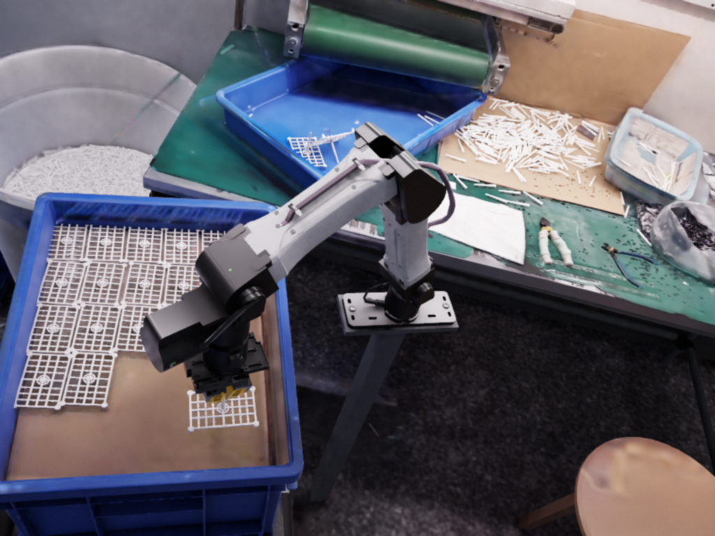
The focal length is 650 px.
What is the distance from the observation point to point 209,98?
145.2 centimetres

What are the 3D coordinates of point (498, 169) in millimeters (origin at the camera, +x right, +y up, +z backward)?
(329, 228, -1506)

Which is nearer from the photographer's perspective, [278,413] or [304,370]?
[278,413]

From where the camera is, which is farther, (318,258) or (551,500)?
(318,258)

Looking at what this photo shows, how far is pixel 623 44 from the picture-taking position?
60.81 inches

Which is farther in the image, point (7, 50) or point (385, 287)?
point (385, 287)

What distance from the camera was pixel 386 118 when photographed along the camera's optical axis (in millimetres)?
1538

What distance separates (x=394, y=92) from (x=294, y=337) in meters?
0.899

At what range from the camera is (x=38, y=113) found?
1826mm

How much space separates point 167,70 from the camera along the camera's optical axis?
70.77 inches

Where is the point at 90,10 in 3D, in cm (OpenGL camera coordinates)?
(-71.2, 68.8, -172.5)

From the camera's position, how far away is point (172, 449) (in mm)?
941

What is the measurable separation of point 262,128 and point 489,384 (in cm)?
127.7

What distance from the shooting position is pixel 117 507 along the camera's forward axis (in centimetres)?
90.8

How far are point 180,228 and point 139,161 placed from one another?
2.827ft

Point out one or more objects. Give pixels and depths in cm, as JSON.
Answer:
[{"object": "white cloth", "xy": [474, 225], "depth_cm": 136.2}, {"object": "cardboard sheet", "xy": [609, 198], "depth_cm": 152.2}, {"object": "grey-blue plastic basket", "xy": [681, 153], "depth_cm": 167.1}]

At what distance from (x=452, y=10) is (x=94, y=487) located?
1.312 meters

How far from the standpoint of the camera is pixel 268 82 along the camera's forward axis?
1.447m
